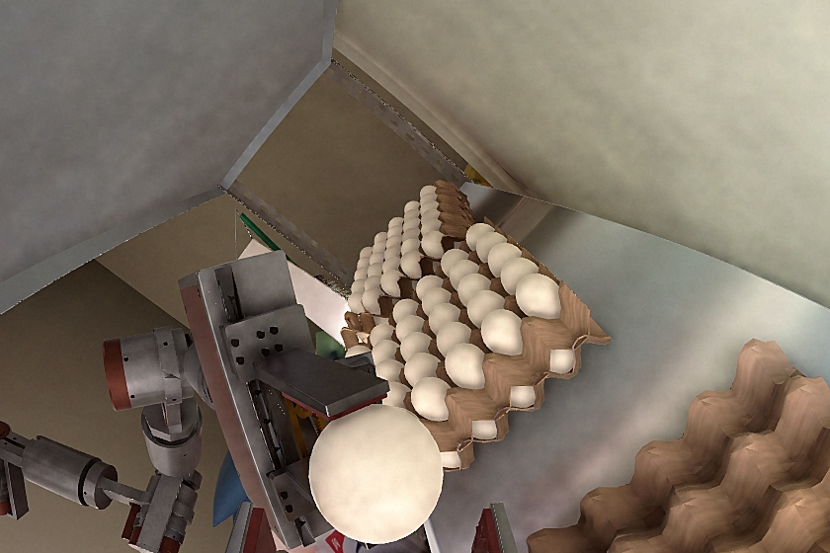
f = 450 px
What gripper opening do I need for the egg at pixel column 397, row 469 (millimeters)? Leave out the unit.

39

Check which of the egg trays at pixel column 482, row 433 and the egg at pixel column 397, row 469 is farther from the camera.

egg trays

